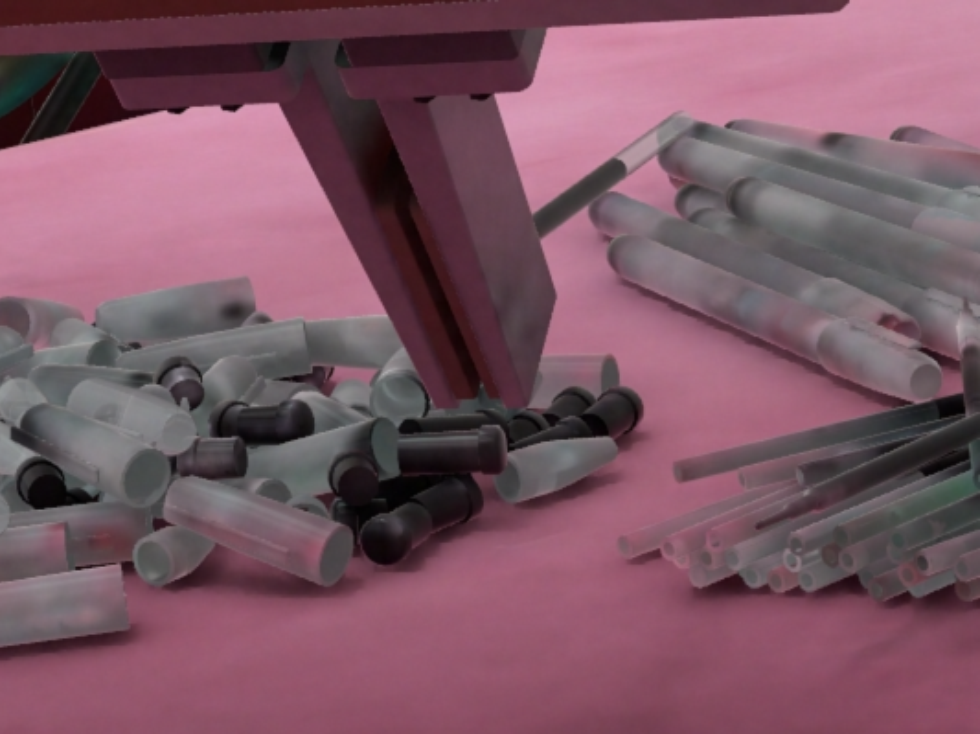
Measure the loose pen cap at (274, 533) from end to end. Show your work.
Real size ≈ 3.3 cm
Opposite edges: (167, 494), (348, 560)
Size in the image = sqrt((348 - 167)^2 + (560 - 494)^2) = 193 px
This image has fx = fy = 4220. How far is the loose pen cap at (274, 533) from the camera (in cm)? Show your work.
Depth = focal length * real size / size in the image = 4220 * 3.3 / 193 = 72.2 cm
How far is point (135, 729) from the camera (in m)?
0.64
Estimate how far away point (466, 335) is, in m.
0.61
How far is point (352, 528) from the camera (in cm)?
71.6
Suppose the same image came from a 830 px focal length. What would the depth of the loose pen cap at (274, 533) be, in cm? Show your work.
Depth = focal length * real size / size in the image = 830 * 3.3 / 193 = 14.2 cm
